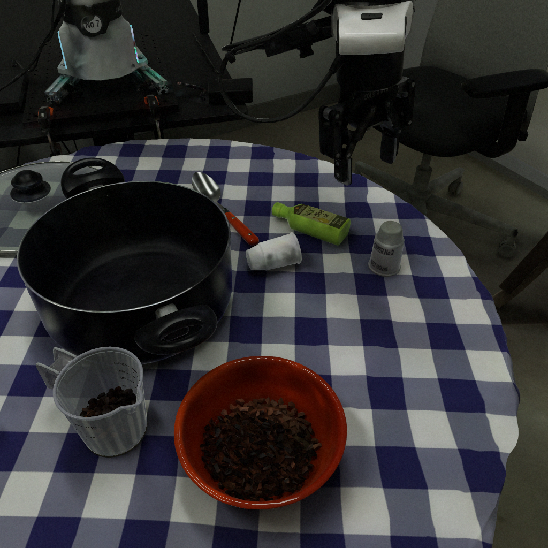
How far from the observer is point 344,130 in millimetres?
637

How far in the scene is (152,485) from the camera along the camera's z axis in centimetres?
52.0

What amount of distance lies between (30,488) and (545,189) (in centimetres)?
218.7

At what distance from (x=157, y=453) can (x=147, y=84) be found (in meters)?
0.844

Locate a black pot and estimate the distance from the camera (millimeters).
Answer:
(109,239), 765 millimeters

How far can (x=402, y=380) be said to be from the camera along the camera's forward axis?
61.4cm

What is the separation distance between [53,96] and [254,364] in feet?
2.624

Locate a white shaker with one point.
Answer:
[259, 259]

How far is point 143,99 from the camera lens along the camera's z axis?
3.651 feet

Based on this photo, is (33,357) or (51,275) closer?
(33,357)

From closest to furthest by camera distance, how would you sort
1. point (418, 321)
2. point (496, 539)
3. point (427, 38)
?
point (418, 321), point (496, 539), point (427, 38)

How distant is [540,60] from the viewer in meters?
1.533

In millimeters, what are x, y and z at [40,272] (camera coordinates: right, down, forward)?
(-293, -2, 671)

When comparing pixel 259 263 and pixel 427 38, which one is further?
pixel 427 38

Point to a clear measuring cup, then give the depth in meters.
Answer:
[98, 365], 0.547 meters

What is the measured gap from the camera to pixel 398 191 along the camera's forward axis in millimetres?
1987

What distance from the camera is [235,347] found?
2.128ft

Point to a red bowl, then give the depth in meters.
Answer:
[313, 390], 0.552 meters

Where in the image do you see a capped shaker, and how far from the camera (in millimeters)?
[389,259], 723 millimeters

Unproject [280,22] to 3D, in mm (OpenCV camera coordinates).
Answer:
(30, -1132, 2411)

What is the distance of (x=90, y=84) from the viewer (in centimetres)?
116.8

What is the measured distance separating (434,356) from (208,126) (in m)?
2.091
